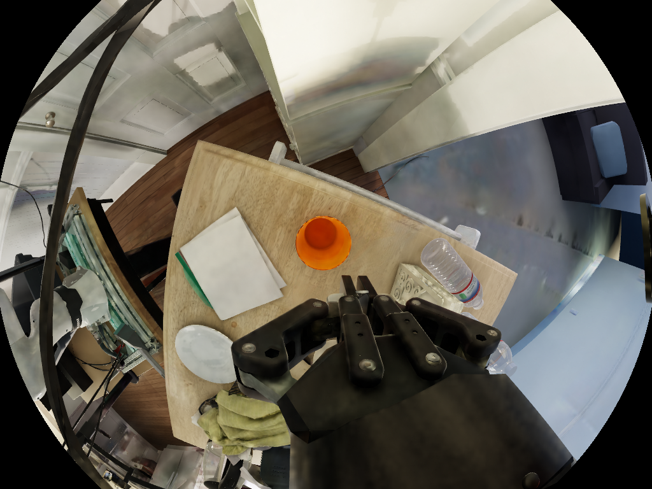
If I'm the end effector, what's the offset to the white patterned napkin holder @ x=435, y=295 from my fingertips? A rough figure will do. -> Right 14 cm, down 6 cm, forward 9 cm.
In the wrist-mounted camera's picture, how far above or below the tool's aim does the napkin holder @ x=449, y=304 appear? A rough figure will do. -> Down 7 cm.
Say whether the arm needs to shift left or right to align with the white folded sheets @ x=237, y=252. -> Left.
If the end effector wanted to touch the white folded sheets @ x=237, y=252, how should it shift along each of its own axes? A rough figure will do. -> Left 16 cm, down 4 cm, forward 22 cm.
